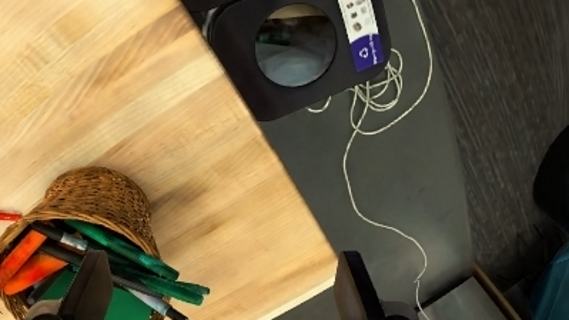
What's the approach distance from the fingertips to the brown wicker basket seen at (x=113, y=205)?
167 mm
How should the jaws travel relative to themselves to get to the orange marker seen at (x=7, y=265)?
left: 177 mm, down: 92 mm, forward: 94 mm
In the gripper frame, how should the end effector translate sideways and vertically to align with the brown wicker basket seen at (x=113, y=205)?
left: 103 mm, down: 77 mm
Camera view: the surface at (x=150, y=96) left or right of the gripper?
left
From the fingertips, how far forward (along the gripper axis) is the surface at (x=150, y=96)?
244 mm
